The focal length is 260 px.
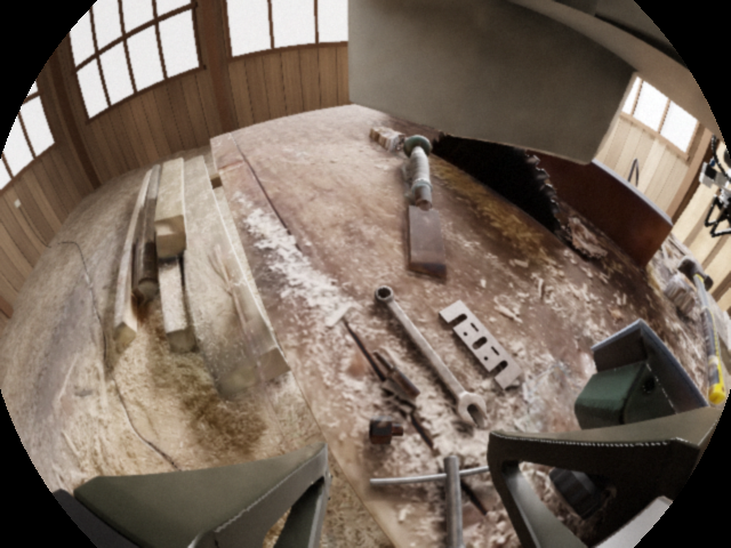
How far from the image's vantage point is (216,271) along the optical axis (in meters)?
0.97

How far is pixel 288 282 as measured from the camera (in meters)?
0.23

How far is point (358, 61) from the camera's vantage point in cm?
1.9

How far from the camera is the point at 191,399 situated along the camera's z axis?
2.589ft

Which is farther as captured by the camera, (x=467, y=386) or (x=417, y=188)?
(x=417, y=188)

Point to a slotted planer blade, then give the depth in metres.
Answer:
(487, 351), 0.184 metres

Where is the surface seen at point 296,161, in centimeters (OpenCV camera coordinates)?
(-11.6, -18.8, 40.4)

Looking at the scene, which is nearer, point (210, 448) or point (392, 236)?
point (392, 236)

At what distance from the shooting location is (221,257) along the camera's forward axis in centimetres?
102.2

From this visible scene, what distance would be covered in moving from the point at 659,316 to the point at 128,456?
1.51 metres

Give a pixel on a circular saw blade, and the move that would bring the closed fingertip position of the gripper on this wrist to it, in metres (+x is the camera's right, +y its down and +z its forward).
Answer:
(465, 153), offset (0.144, -0.256, 0.296)

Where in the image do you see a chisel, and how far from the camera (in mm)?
(422,217), 280 mm

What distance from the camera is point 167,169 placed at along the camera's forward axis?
129.2cm

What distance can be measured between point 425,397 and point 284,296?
14.2 cm

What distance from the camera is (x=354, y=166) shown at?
38.7 cm

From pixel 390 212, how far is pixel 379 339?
0.16 meters

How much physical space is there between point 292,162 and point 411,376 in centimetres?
37.5

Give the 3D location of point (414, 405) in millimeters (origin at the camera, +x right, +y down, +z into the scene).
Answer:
(33, 90, 162)

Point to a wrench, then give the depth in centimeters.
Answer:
(442, 369), 17.5 centimeters

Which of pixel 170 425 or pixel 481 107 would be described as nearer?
pixel 481 107

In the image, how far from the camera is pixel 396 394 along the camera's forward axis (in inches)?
6.62
